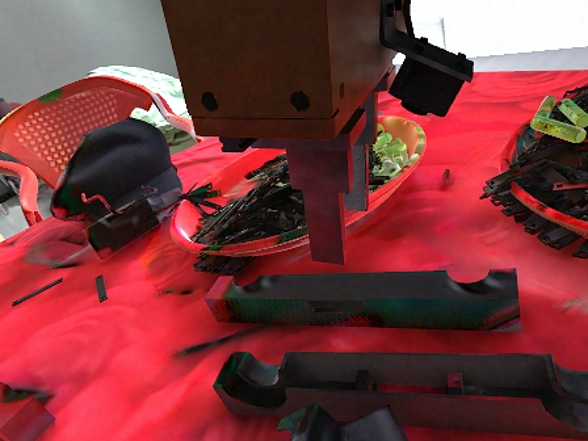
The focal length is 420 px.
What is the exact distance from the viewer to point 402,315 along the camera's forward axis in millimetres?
242

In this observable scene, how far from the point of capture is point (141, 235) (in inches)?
19.31

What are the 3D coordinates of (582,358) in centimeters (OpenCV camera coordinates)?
(13.7, 6.6, 19.7)

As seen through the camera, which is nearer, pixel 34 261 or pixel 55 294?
pixel 55 294

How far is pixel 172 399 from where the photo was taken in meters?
0.261

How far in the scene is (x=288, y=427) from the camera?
17.5 cm

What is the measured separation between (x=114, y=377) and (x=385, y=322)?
19.3 centimetres

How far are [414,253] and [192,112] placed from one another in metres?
0.222

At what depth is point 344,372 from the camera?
0.732ft

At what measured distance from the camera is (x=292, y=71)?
10.5cm

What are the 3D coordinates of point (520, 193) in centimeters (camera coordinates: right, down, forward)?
(15.1, -1.8, 27.8)

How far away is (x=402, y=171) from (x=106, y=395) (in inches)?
10.54

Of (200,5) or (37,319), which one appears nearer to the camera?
(200,5)

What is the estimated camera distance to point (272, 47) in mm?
104

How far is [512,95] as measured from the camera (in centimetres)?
48.5

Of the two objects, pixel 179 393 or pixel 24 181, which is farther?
pixel 24 181

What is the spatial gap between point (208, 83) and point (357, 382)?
0.538 feet
